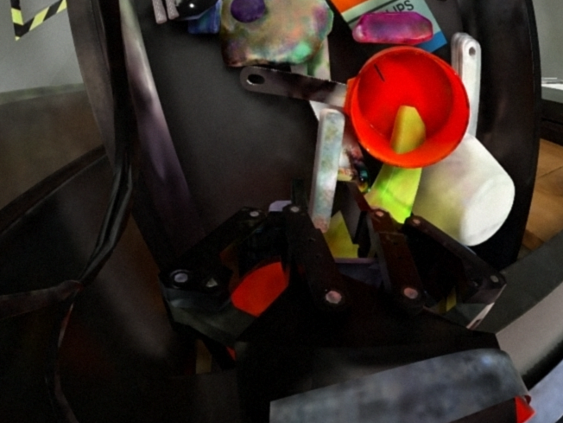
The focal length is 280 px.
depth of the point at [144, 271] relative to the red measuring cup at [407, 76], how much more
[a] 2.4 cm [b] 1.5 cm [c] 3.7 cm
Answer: c
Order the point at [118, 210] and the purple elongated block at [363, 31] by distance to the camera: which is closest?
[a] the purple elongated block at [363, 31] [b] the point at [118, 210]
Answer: b
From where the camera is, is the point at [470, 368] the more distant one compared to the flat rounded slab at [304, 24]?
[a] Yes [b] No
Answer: b
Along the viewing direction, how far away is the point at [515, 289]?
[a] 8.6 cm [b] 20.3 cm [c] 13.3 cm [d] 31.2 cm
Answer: c
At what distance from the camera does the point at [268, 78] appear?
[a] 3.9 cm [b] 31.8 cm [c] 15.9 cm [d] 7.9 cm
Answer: c
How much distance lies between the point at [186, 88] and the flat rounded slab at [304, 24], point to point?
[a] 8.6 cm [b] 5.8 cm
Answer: a
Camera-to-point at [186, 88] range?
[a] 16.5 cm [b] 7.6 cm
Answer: a
